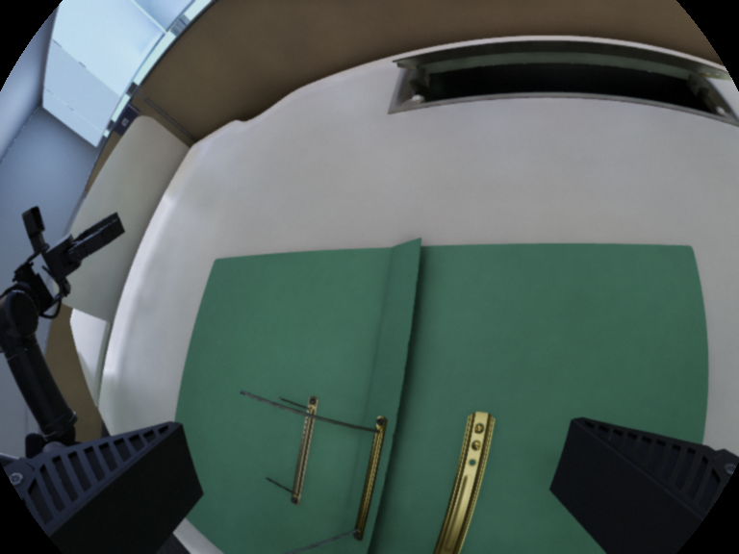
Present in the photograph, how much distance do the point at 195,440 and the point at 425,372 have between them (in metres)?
0.275

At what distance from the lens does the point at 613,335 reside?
0.133 meters

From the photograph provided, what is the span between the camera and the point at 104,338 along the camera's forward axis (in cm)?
51.9

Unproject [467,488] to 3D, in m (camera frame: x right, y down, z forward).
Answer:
(0.062, 0.133, 0.138)

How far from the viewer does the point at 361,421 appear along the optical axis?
187 millimetres

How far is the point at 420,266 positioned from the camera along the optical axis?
214 mm

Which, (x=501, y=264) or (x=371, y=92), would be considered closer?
(x=501, y=264)

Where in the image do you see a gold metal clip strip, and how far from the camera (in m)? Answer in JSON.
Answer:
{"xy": [452, 521], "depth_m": 0.131}

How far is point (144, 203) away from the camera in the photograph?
0.587 metres

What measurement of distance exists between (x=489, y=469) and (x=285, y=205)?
32.7cm

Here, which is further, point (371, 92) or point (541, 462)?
point (371, 92)

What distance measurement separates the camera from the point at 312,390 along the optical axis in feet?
0.698

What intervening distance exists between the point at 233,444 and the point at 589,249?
349mm

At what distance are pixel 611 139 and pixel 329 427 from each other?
35.1 cm

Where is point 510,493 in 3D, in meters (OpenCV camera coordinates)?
(0.087, 0.135, 0.125)

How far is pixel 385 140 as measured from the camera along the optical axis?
291 millimetres

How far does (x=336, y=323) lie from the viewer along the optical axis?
0.744 feet
